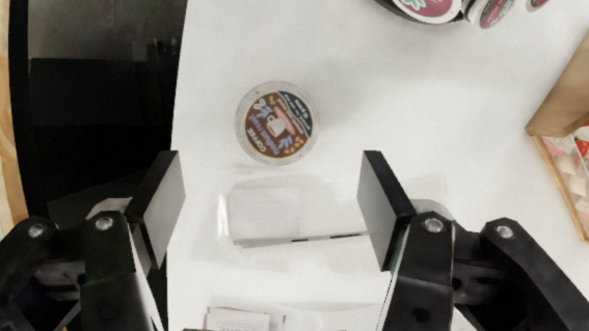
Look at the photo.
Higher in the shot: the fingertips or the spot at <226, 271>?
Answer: The fingertips
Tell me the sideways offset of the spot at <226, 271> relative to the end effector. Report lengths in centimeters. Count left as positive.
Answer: 3.5
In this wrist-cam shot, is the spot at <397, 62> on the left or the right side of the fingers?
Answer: right
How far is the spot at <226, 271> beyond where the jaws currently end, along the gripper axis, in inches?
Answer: 2.7
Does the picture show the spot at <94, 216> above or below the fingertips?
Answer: Below
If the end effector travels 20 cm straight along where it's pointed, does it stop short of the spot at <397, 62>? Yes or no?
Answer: No
